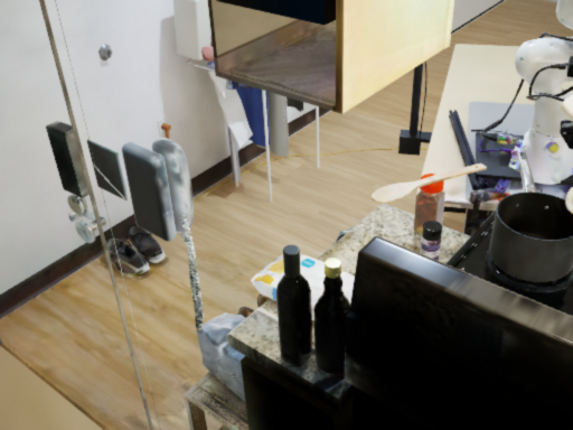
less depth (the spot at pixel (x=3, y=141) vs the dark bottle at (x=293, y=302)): The dark bottle at (x=293, y=302).
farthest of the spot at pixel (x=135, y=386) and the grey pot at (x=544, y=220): The spot at pixel (x=135, y=386).
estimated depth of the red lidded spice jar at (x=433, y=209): 154 centimetres.
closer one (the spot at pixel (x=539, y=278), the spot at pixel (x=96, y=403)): The spot at pixel (x=539, y=278).
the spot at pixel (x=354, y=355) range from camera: 112 centimetres.
